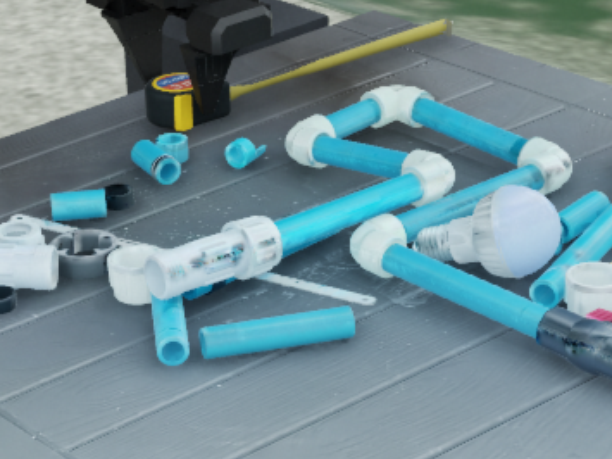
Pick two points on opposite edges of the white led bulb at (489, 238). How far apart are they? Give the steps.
Physical span ≈ 5.3 cm
Edges: (474, 209), (510, 277)
Apparent span = √((510 − 474)² + (277 − 209)²) = 77 px
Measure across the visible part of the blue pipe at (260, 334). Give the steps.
Physical span ≈ 10.3 cm
Edges: (200, 344), (355, 320)
Apparent span = √((355 − 200)² + (344 − 320)²) = 157 px
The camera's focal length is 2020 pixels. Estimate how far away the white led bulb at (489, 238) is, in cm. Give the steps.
Depth = focal length × physical span / apparent span = 2020 × 5.3 / 77 = 139.0 cm
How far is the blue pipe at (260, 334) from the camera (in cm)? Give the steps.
Depth = focal length × physical span / apparent span = 2020 × 10.3 / 157 = 132.5 cm
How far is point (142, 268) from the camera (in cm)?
139.6
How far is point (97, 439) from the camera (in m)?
1.255
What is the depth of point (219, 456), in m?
1.227
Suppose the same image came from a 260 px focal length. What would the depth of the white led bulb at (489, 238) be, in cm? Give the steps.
Depth = focal length × physical span / apparent span = 260 × 5.3 / 77 = 17.9 cm
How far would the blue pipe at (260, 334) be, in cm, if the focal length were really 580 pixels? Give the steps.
Depth = focal length × physical span / apparent span = 580 × 10.3 / 157 = 38.1 cm
